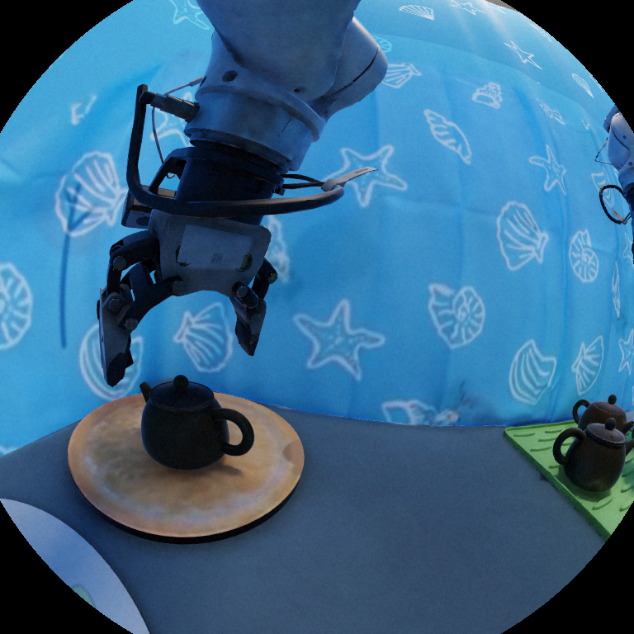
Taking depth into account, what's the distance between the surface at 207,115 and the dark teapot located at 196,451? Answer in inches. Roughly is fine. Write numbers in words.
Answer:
Eight inches
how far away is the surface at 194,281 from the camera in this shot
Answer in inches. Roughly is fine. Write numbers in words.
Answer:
Five inches
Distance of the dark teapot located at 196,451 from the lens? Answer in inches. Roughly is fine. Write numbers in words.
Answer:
Six inches
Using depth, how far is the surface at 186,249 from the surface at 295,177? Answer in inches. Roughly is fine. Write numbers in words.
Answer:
Three inches
